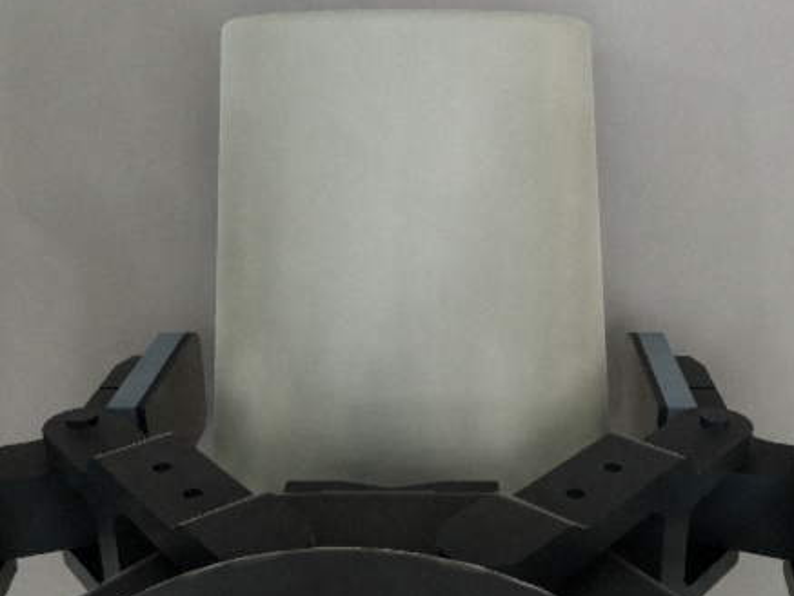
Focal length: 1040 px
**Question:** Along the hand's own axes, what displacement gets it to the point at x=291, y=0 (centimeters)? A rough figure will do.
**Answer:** Left 3cm, up 7cm, forward 3cm.

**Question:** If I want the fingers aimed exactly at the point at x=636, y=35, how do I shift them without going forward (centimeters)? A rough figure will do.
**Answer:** Right 5cm, up 6cm.

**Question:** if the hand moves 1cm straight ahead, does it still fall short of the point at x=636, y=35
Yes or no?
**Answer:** Yes.

